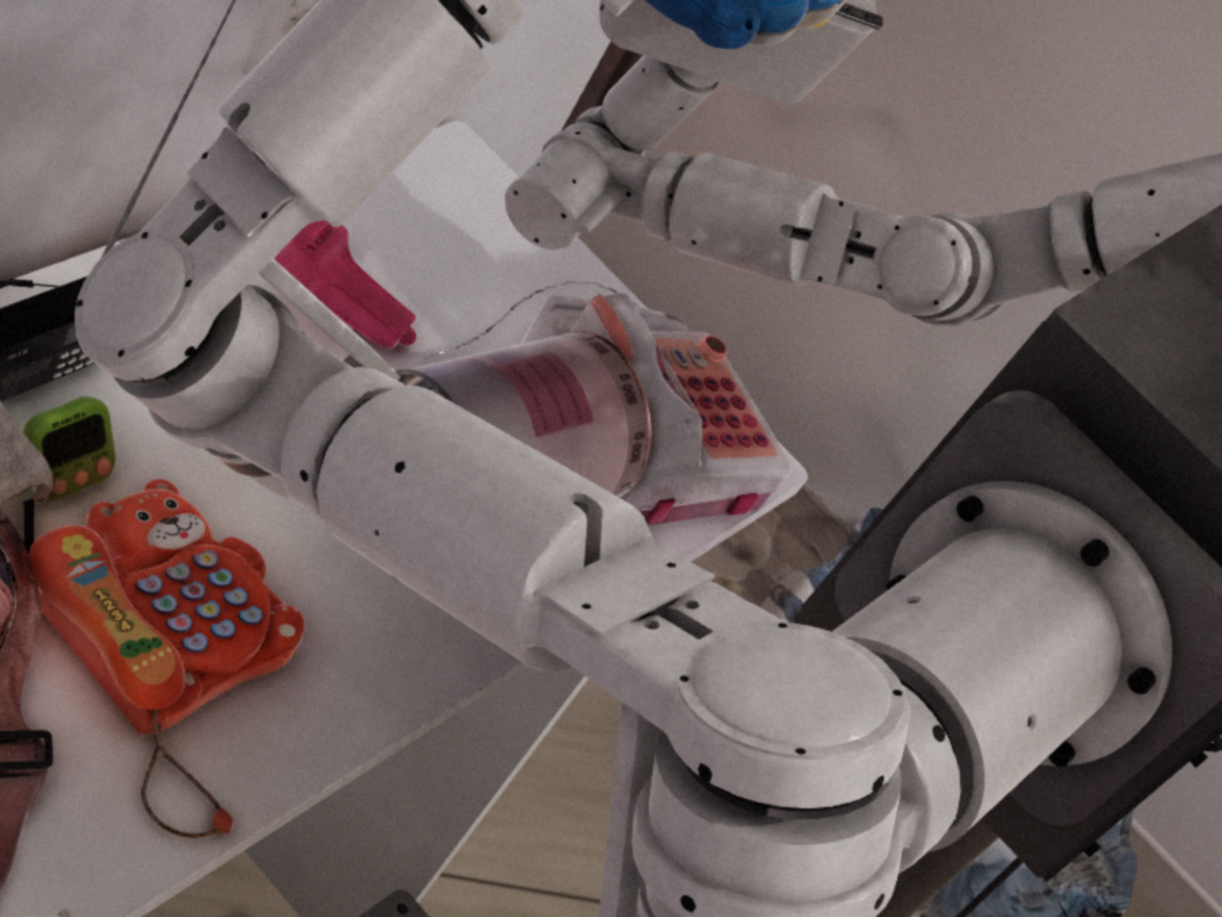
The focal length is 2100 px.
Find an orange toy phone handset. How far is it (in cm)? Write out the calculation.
Location: (60, 563)
Edge pixels: (48, 531), (167, 706)
Size in the image = sqrt((167 - 48)^2 + (706 - 531)^2) = 212 px
True size ≈ 13.3 cm
Depth = focal length * true size / size in the image = 2100 * 13.3 / 212 = 131.7 cm
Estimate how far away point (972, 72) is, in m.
2.663
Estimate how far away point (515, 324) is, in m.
1.687
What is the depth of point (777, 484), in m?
1.638
